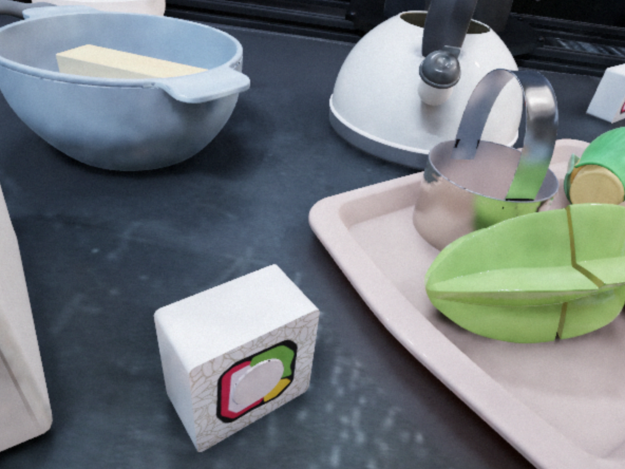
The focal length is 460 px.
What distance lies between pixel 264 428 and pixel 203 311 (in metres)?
0.042

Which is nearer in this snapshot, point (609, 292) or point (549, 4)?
point (609, 292)

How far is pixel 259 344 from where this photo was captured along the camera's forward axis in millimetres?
114

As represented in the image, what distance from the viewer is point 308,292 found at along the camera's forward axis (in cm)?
17.9

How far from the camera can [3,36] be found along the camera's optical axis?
228 millimetres

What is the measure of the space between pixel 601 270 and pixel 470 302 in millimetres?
42

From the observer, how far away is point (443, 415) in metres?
0.141

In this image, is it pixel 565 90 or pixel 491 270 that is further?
pixel 565 90

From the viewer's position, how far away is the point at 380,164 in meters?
0.269

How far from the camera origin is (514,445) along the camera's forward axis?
123 mm

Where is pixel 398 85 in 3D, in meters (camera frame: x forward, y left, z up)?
(0.250, -0.047, 0.082)

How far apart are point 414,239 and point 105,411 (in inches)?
5.46

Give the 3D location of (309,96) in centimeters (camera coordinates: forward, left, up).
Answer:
(34.4, 0.2, 10.3)

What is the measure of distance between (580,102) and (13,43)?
41.4cm

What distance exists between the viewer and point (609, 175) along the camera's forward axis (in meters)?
0.205

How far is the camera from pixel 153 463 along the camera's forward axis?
12.2 centimetres

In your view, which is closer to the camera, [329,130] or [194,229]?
[194,229]
